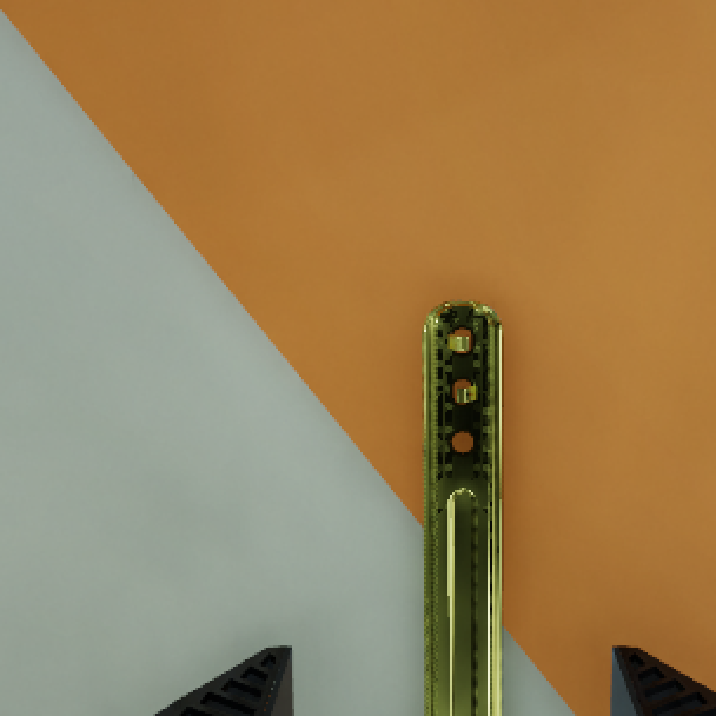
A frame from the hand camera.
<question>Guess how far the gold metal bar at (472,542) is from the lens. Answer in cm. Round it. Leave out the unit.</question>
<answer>22</answer>
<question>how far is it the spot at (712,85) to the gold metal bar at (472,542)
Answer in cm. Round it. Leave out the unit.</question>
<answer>10</answer>
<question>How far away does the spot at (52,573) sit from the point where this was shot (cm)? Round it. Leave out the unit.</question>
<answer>23</answer>
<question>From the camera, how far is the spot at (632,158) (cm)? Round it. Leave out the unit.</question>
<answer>20</answer>
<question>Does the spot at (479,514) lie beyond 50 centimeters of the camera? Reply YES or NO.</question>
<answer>NO</answer>
